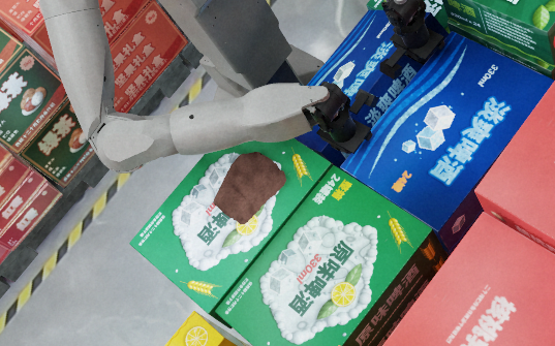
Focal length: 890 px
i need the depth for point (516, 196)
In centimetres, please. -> 154cm
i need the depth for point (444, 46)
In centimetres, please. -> 193cm
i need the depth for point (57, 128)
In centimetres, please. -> 320cm
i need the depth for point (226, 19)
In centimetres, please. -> 219cm
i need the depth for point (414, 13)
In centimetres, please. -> 182cm
